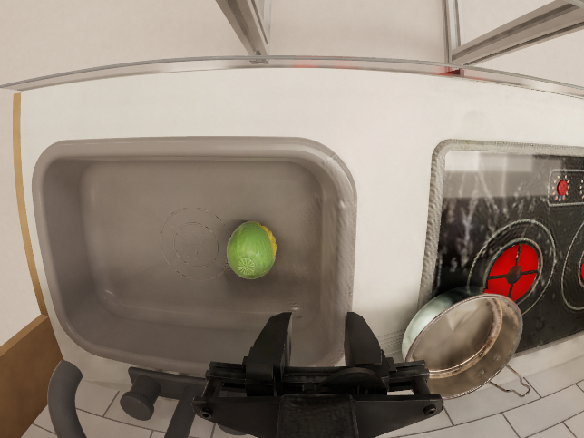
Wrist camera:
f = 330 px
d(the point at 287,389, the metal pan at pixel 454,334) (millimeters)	158
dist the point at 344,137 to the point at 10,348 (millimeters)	303
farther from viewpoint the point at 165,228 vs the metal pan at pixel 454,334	point at 165,228
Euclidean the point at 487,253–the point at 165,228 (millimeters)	256
